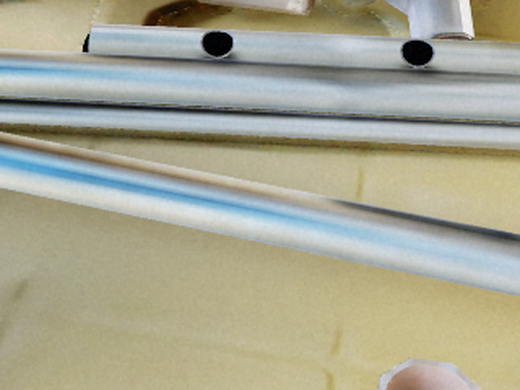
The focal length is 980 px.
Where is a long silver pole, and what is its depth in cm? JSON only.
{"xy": [166, 202], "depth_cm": 35.0}
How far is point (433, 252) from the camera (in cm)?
33.0
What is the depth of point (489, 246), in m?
0.33
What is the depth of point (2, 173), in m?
0.36
